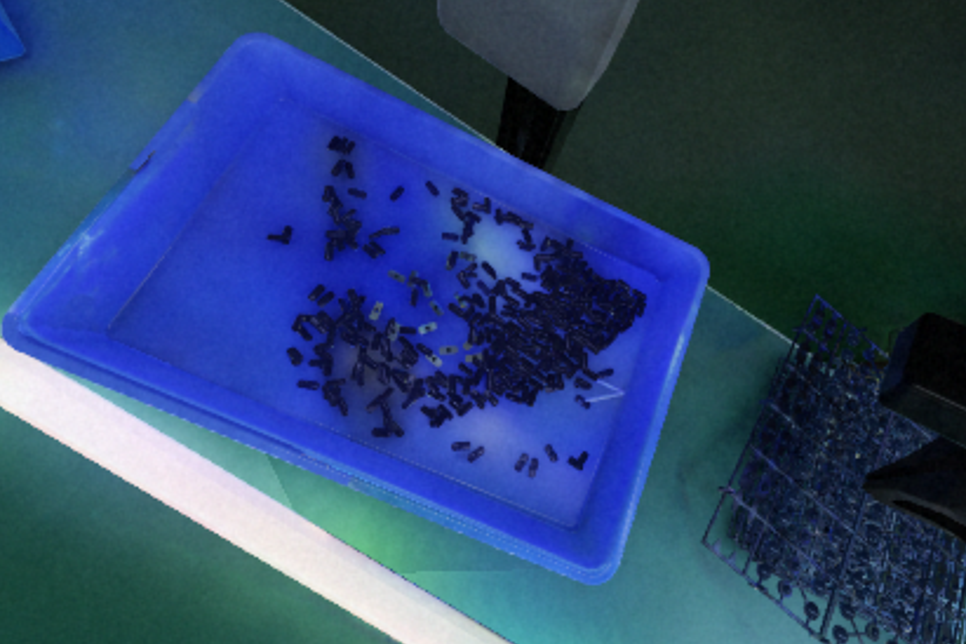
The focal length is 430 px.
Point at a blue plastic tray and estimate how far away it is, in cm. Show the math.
Pixel: (186, 280)
Opposite edges: (115, 181), (667, 407)
Span in the image = sqrt((667 - 115)^2 + (407 - 181)^2) = 596 px
Physical span ≈ 46.9 cm
Depth = focal length * physical span / span in the image = 430 * 46.9 / 596 = 33.8 cm
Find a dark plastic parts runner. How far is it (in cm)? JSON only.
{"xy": [812, 518], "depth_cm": 25.3}
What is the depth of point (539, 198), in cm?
41.3
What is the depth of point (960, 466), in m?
0.216
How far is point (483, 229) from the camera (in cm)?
42.8
